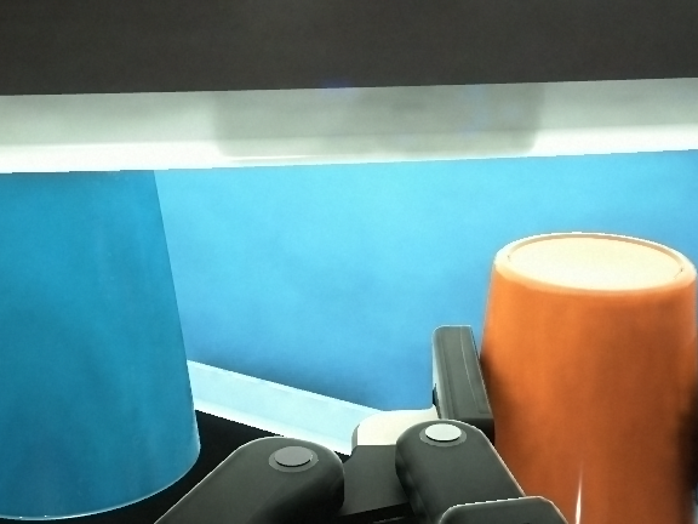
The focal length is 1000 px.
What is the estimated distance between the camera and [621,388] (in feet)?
0.464

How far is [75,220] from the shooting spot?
5.58 inches

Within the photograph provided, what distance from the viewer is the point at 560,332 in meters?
0.142

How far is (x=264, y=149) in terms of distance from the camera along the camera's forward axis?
11.5 cm

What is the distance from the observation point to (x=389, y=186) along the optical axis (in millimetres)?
264

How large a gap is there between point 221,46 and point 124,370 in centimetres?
5.3

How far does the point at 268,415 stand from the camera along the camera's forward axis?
27.5cm

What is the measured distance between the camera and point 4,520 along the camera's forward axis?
1.322m

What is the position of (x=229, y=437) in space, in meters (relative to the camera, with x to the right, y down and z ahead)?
(-0.183, 0.268, 1.536)

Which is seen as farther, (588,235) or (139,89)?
(588,235)

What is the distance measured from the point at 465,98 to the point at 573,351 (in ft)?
0.147

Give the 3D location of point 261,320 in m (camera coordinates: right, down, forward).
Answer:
(-0.026, 0.017, 0.294)

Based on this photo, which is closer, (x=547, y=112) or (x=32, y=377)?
(x=547, y=112)

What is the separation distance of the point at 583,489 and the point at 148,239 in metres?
0.074

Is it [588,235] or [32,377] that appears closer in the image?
[32,377]

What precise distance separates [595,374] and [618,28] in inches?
1.88

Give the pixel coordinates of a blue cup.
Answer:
(63, 381)

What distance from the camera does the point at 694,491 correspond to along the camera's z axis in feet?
0.506
